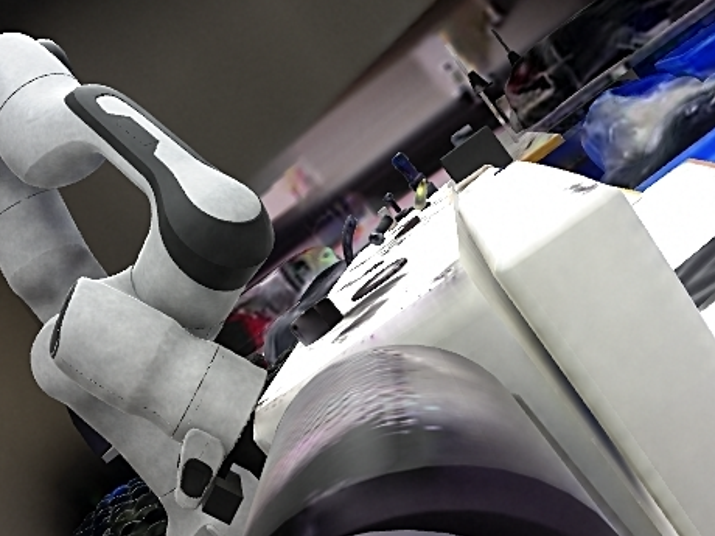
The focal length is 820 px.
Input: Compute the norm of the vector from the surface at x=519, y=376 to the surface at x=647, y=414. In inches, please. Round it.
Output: Approx. 2 inches.
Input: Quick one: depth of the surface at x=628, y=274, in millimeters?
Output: Approx. 289 millimeters.
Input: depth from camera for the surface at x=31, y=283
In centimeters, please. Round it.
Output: Approx. 94 centimeters.
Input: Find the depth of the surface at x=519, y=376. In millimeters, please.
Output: Approx. 297 millimeters.
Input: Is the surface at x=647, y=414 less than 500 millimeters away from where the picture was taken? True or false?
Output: True.
